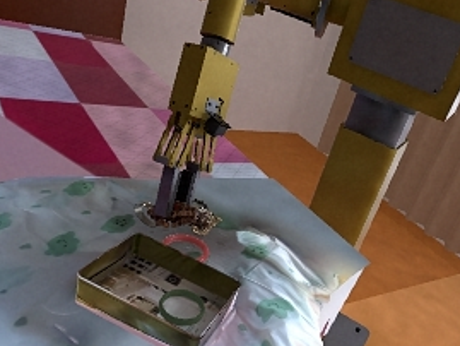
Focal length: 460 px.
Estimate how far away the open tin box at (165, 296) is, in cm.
68.8
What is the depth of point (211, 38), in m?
0.629
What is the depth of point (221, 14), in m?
0.622
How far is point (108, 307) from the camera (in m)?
0.648
